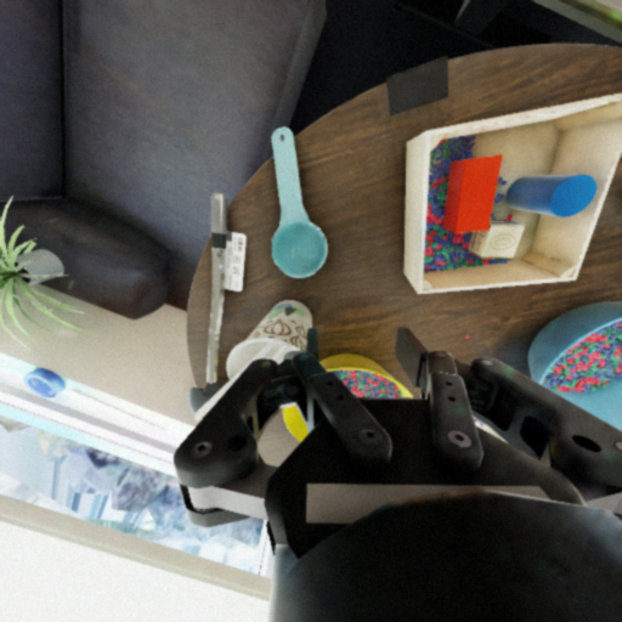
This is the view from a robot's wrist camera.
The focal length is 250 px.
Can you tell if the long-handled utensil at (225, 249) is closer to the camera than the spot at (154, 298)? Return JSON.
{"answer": true}
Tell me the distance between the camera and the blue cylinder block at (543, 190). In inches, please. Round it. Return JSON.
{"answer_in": 8}
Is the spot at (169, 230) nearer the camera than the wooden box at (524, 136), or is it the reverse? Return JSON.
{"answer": "wooden box at (524, 136)"}
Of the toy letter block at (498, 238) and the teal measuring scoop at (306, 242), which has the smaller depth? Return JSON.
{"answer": "toy letter block"}
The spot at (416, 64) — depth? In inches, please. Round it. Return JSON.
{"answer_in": 37}
